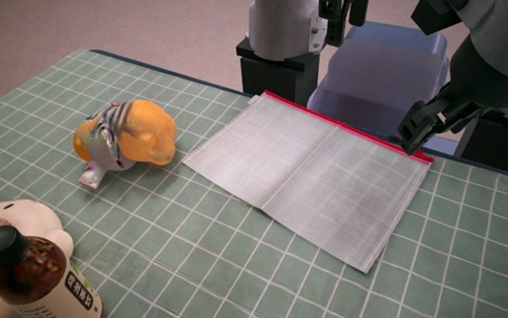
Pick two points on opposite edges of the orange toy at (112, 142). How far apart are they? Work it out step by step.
Physical span ≈ 15.8 cm
Edge pixels: (78, 155), (174, 121)
Span in the image = √((174 - 78)² + (155 - 121)²) = 102 px
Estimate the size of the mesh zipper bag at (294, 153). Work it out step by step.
Physical span ≈ 33.9 cm
Edge pixels: (234, 118), (401, 217)
Span in the image = √((401 - 234)² + (217 - 118)²) = 194 px
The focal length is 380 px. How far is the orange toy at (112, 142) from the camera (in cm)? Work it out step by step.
Depth = focal length × physical span / span in the image = 380 × 15.8 / 102 = 58.9 cm
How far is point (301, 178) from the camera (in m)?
0.604
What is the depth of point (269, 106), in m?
0.737
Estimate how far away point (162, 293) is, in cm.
48.8
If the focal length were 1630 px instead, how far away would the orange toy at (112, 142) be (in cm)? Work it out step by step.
Depth = focal length × physical span / span in the image = 1630 × 15.8 / 102 = 252.5 cm
